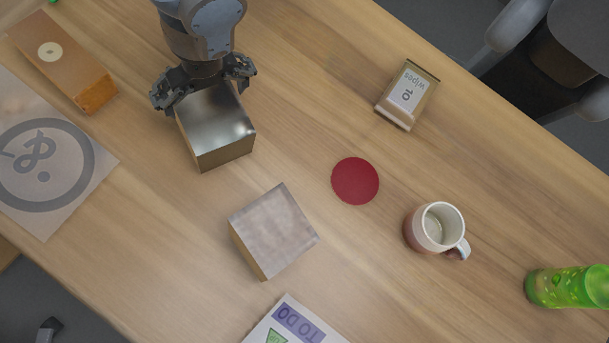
* **the upright box at (265, 222) distance from lens:** 560 mm.
* **depth to the orange small box at (99, 86):** 664 mm.
* **the spot at (455, 322) range from camera:** 711 mm.
